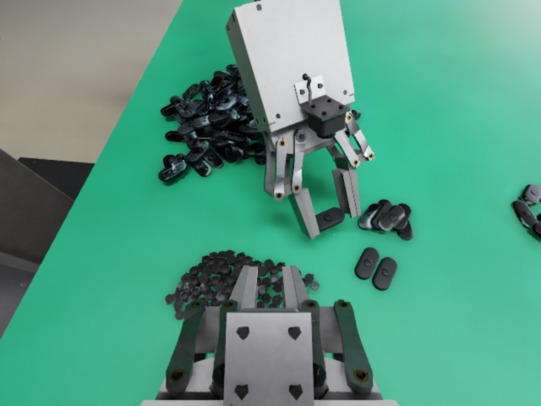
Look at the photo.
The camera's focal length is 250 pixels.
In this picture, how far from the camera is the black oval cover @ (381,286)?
The distance between the lens and the black oval cover @ (381,286) is 0.30 m.
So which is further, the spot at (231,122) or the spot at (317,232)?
Between the spot at (317,232) and the spot at (231,122), the one that lies farther from the camera is the spot at (231,122).
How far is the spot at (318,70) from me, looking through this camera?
The camera is separated from the spot at (318,70) by 0.22 m.
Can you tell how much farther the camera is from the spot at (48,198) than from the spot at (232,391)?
The extra depth of the spot at (48,198) over the spot at (232,391) is 0.40 m.
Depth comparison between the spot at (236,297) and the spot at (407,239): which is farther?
Between the spot at (236,297) and the spot at (407,239), the more distant from the lens is the spot at (407,239).
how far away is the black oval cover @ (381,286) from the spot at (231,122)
Taking depth into account, the spot at (231,122) and the black oval cover @ (381,286) are 0.32 m apart.
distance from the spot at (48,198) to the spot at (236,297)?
The 3D distance between the spot at (48,198) and the spot at (236,297) comes to 0.51 m.
